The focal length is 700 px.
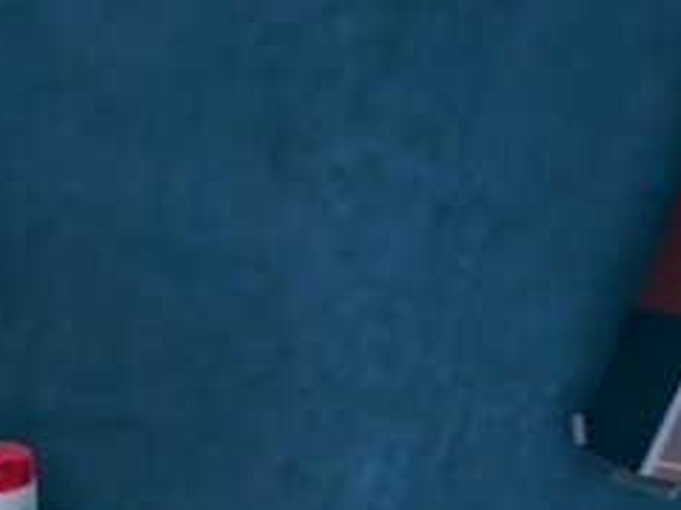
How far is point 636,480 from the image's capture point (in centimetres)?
16.0

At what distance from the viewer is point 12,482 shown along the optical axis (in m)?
0.095

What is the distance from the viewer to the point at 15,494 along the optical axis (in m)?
0.095

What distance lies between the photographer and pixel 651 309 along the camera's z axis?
164 mm
